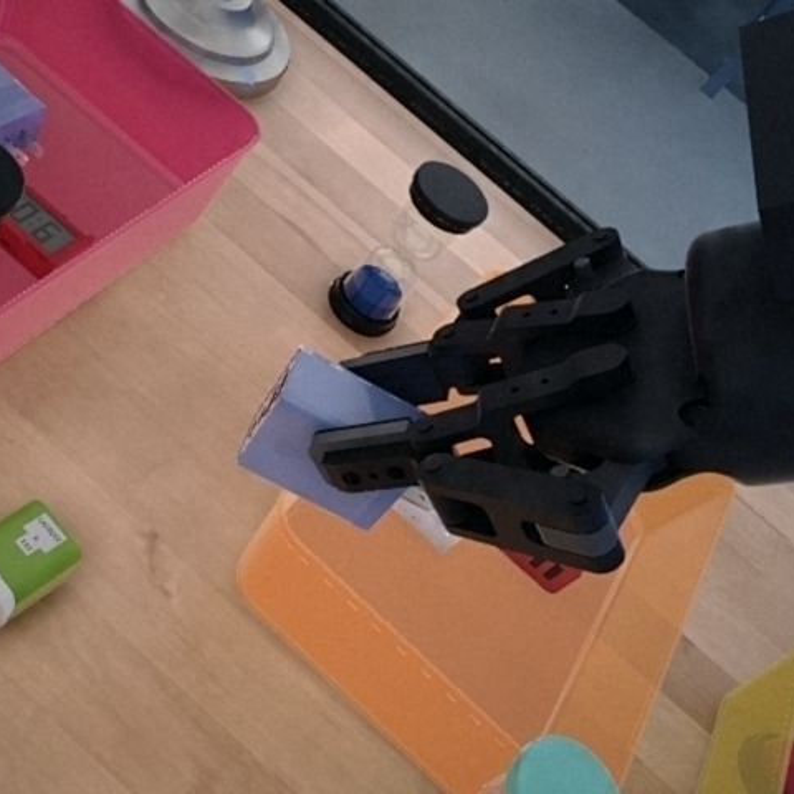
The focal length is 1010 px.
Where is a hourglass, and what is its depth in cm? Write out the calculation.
Location: (371, 311)
Endpoints: (349, 329), (466, 173)
Size in pixels = sqrt((466 - 349)**2 + (329 - 173)**2) = 195 px
Real size ~ 11.0 cm
Distance from the camera = focal length * real size / size in pixels = 1010 * 11.0 / 195 = 57.0 cm
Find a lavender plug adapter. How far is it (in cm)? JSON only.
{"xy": [2, 101], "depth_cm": 53.2}
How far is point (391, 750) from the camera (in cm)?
45.1
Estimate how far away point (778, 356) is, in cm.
25.4
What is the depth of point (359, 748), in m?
0.45
